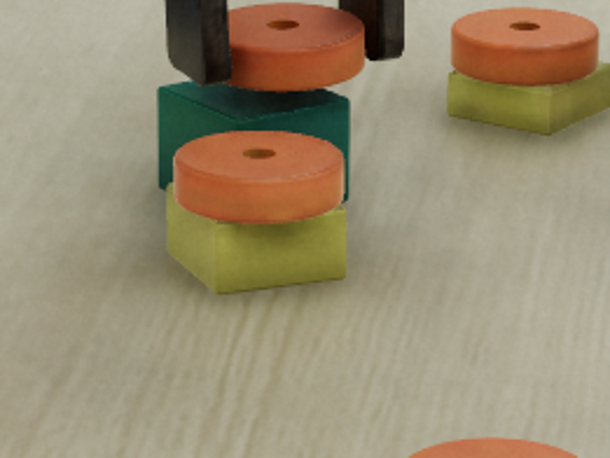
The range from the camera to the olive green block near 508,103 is 990 millimetres.
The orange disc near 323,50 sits 911 millimetres from the camera.
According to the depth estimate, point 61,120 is 997 millimetres from the camera.
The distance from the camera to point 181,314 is 864 millimetres.
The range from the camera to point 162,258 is 898 millimetres.
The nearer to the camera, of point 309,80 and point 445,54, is point 309,80.
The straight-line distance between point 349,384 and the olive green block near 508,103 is 181 millimetres.
